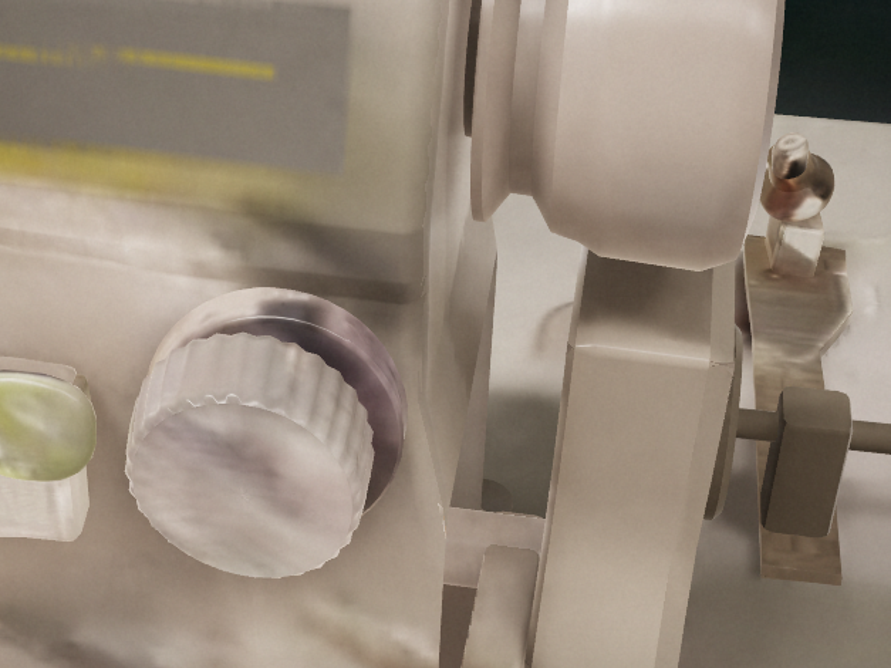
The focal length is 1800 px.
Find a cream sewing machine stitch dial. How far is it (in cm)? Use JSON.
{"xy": [274, 501], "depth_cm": 29.7}
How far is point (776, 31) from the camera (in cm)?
28.6
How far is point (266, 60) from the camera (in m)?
0.283
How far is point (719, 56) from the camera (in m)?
0.283
